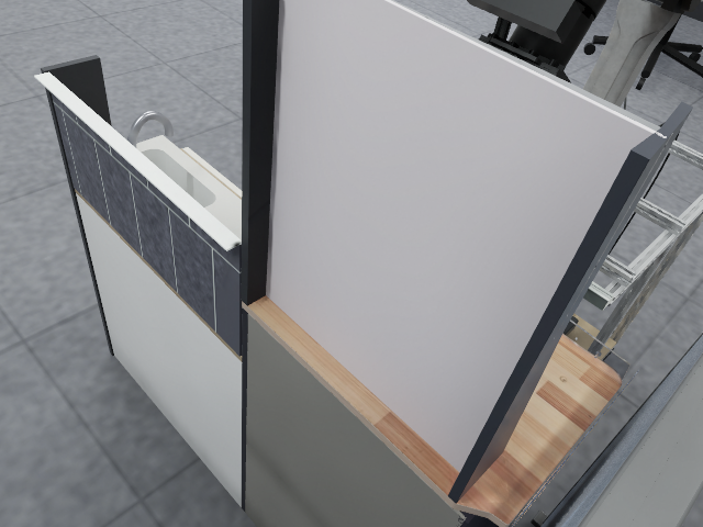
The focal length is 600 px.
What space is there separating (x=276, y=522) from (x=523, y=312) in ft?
2.489

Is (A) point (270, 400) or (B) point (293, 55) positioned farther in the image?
(A) point (270, 400)

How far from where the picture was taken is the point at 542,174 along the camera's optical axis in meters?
0.395

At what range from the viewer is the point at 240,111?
219.9cm

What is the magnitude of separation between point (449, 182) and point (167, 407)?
97.0 centimetres

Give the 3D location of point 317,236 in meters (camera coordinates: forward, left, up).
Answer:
(0.617, 0.035, 0.028)

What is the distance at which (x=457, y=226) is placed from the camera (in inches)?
18.52

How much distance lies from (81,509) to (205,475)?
23.0 centimetres

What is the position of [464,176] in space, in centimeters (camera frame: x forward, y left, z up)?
(44.4, -8.4, 6.5)

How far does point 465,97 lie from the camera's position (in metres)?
0.413

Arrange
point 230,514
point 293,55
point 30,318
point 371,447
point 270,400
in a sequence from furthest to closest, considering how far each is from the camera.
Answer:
point 30,318
point 230,514
point 270,400
point 371,447
point 293,55

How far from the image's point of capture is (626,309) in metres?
1.142

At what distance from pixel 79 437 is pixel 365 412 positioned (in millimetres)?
826

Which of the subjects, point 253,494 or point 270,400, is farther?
point 253,494

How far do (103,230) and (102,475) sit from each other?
500 millimetres

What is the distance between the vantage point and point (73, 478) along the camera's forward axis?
115.9 cm

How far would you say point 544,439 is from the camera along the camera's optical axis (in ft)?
2.164

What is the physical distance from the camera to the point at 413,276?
53.5 cm

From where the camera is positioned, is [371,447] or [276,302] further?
[276,302]

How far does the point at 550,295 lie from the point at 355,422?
0.316 metres

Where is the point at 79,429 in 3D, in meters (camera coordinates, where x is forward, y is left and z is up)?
(1.232, 0.562, -0.344)

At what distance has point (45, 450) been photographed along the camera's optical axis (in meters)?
1.191

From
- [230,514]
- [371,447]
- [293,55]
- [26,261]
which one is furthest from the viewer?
[26,261]
